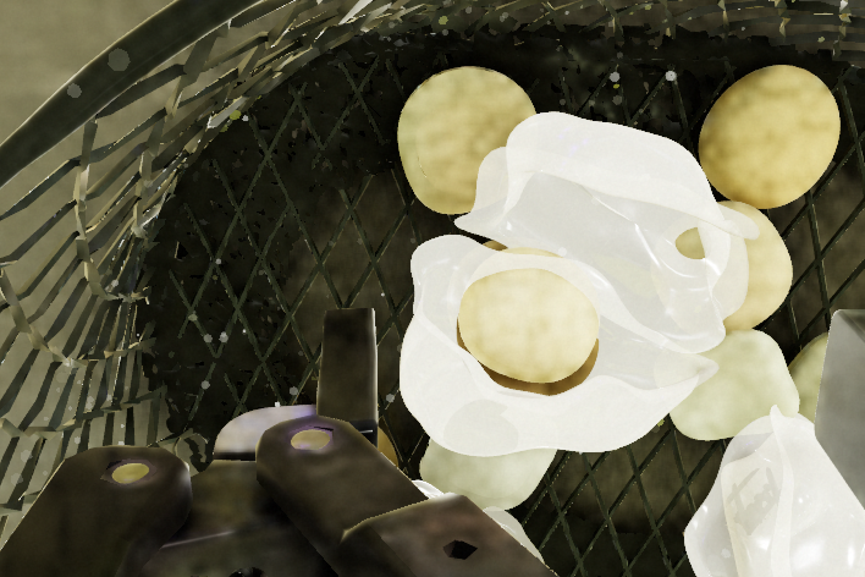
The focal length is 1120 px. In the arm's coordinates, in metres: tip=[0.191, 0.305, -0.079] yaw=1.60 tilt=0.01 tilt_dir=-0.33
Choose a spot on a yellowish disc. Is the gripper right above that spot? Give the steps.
Yellowish disc: at (777, 132)
Spot straight below the gripper: (572, 308)
Offset right in the image ≈ 0.034 m
Offset up in the image ≈ 0.028 m
Image right, in the arm's axes = (cos(yaw), sin(yaw)) = (cos(1.60), sin(1.60)) = (-0.029, 1.000)
Image up, in the arm's axes = (-sin(yaw), cos(yaw)) = (-1.000, -0.029)
Move = offset right × image right + offset up × image up = 0.034 × (-0.029, 1.000) + 0.028 × (-1.000, -0.029) = (-0.029, 0.033) m
New position = tip + move = (0.191, 0.305) + (-0.029, 0.033) = (0.162, 0.338) m
Distance to move = √((-0.029)² + 0.033²) = 0.044 m
Lined up (within 0.02 m)? 0.044 ≥ 0.02, so no
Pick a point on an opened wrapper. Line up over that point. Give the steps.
Opened wrapper: at (563, 204)
Spot straight below the gripper: (572, 308)
Offset right in the image ≈ -0.002 m
Offset up in the image ≈ 0.016 m
Image right, in the arm's axes = (cos(yaw), sin(yaw)) = (cos(1.60), sin(1.60)) = (-0.029, 1.000)
Image up, in the arm's axes = (-sin(yaw), cos(yaw)) = (-1.000, -0.029)
Move = offset right × image right + offset up × image up = -0.002 × (-0.029, 1.000) + 0.016 × (-1.000, -0.029) = (-0.016, -0.002) m
New position = tip + move = (0.191, 0.305) + (-0.016, -0.002) = (0.175, 0.303) m
Distance to move = √((-0.016)² + (-0.002)²) = 0.016 m
Lined up before moving (within 0.02 m)? 0.016 < 0.02, so yes
